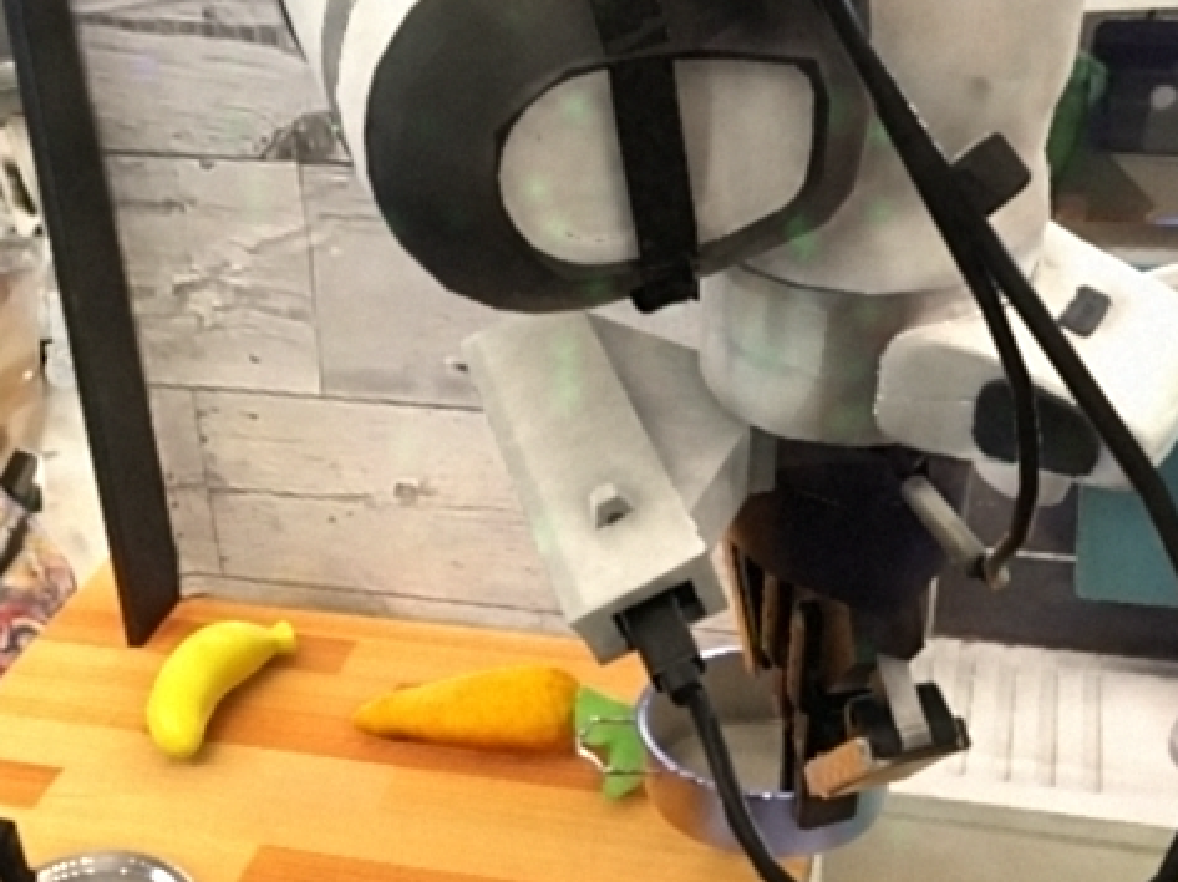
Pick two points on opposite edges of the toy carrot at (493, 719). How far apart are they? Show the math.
Real span ≈ 3.6 cm
Edges: (493, 670), (493, 752)
Span in pixels = 752 − 670 = 82 px
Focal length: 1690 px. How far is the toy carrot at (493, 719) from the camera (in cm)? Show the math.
Distance = focal length × real span ÷ span in pixels = 1690 × 3.6 ÷ 82 = 74.2 cm
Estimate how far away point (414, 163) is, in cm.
35.2
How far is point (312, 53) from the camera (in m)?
0.409
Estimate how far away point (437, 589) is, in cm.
82.3
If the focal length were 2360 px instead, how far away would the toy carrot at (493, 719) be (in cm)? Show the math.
Distance = focal length × real span ÷ span in pixels = 2360 × 3.6 ÷ 82 = 103.6 cm
